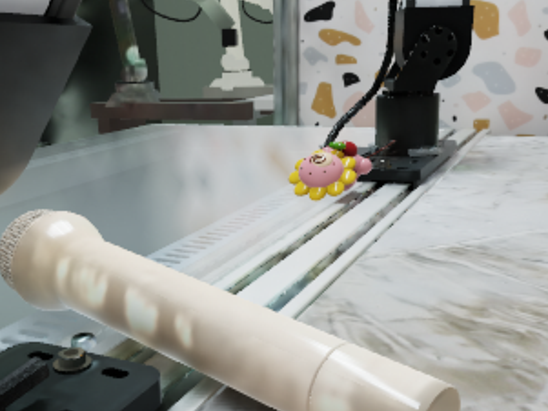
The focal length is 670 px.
- Guess how far the spot at (x=141, y=260) is from the lens. Reply in plain English.
- It's roughly 28 centimetres from the lens.
- Need to know the nearer one: the spot at (x=148, y=266) or the spot at (x=439, y=19). Reply in plain English.
- The spot at (x=148, y=266), by the look of it.
- depth of the spot at (x=514, y=113)
Reply in plain English.
- Around 96 centimetres.
- Where along the depth axis is the spot at (x=423, y=139), counting from the camera? Reply in plain English.
- Approximately 67 centimetres.
